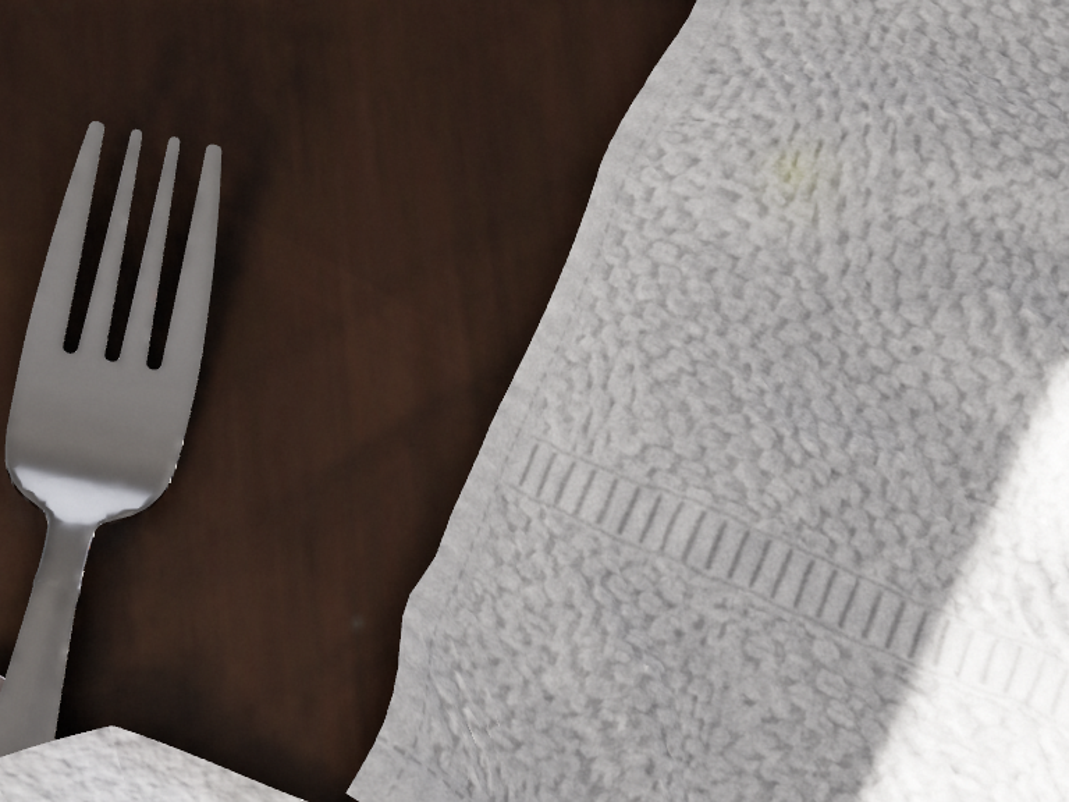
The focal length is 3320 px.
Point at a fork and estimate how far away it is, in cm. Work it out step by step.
Pixel: (61, 442)
Opposite edges: (5, 435), (175, 469)
Span in pixels = sqrt((175 - 5)**2 + (469 - 435)**2) = 173 px
Actual span ~ 2.7 cm
Distance from the camera = focal length * actual span / span in pixels = 3320 * 2.7 / 173 = 51.8 cm
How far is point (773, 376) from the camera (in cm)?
52.9
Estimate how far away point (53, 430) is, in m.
0.517
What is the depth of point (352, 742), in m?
0.502
